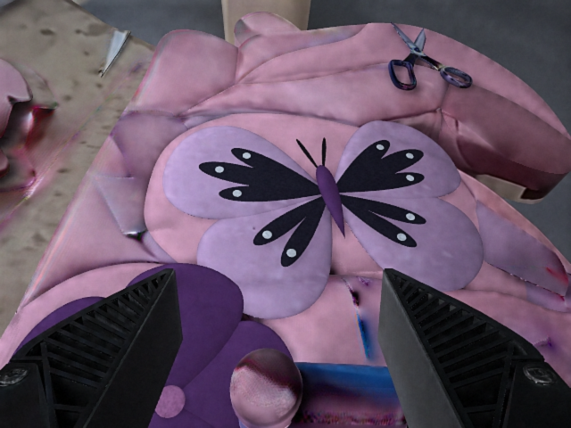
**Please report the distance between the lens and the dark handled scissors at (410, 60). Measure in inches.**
roughly 25.1 inches

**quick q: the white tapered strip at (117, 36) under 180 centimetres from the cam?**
yes

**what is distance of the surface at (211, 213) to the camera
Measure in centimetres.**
roughly 43.9 centimetres

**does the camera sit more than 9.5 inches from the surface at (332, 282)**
yes

